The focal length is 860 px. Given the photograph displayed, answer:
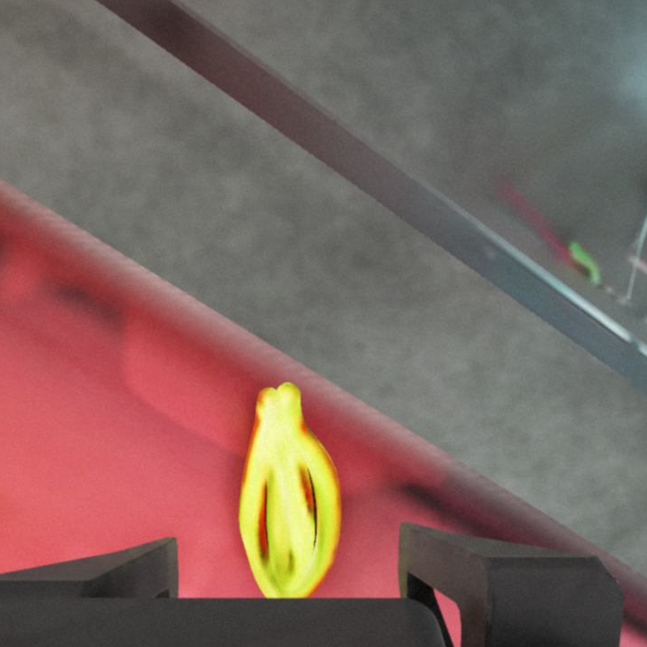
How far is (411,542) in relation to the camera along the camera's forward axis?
182 millimetres

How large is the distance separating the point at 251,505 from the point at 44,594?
4.30 inches

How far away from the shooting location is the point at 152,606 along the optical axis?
12.0 cm

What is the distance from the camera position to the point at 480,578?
13.0 centimetres

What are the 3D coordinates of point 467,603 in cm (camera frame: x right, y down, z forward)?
(2.3, 4.5, 13.7)

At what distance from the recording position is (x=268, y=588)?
0.240 meters

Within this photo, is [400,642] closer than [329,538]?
Yes

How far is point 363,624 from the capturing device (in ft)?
0.382

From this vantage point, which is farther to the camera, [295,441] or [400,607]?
[295,441]

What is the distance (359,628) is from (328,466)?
10.8 cm

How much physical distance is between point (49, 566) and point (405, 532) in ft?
0.267

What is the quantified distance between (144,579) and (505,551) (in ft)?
0.225

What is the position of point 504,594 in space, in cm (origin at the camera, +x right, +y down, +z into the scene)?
(2.7, 4.0, 12.6)

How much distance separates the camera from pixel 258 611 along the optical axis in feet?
0.392

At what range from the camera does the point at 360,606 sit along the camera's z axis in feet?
0.396

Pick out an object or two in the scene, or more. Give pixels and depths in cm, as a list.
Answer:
- yellow loop petal (287, 498): 22.8 cm

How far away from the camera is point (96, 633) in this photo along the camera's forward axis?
0.115 m
